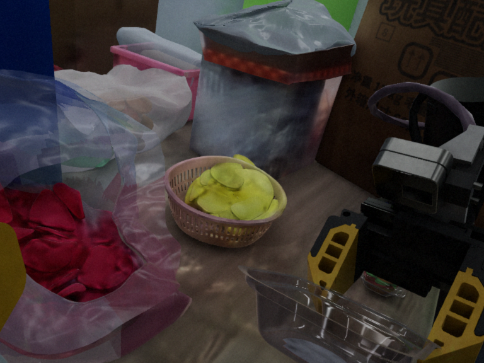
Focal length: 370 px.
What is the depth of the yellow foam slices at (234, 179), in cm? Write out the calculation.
Physical size ≈ 11.3 cm
Edges: (210, 170), (267, 192)
Size in pixels = √((267 - 210)² + (192 - 170)²) = 61 px
Distance from the camera = focal length × physical size / size in pixels = 370 × 11.3 / 61 = 68.5 cm
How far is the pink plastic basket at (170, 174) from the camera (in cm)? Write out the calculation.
Physical size ≈ 19.2 cm
Edges: (169, 201), (286, 201)
Size in pixels = 286 - 169 = 117 px
Distance from the camera = focal length × physical size / size in pixels = 370 × 19.2 / 117 = 60.7 cm
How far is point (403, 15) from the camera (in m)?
0.773
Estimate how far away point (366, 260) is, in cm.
30.9
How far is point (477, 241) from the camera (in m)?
0.242
